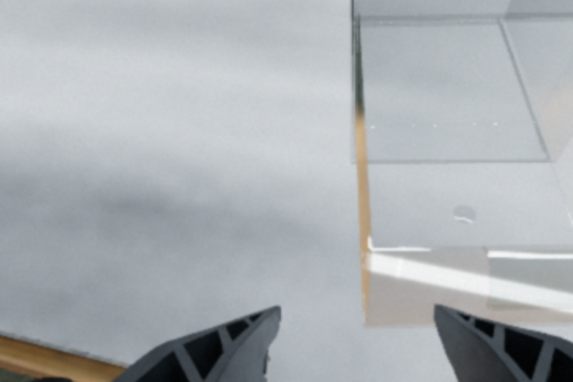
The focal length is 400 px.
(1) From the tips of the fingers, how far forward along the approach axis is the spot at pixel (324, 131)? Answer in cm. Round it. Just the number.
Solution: 23
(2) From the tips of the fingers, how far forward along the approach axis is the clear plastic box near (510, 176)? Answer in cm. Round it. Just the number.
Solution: 18
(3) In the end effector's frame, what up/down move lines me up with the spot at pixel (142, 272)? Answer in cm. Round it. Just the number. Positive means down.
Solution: +4
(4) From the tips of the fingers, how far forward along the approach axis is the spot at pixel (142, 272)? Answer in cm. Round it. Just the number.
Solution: 13
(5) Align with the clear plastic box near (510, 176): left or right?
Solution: right
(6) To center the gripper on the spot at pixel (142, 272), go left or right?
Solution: left
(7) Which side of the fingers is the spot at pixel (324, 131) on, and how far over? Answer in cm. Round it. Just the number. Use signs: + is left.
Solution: +2
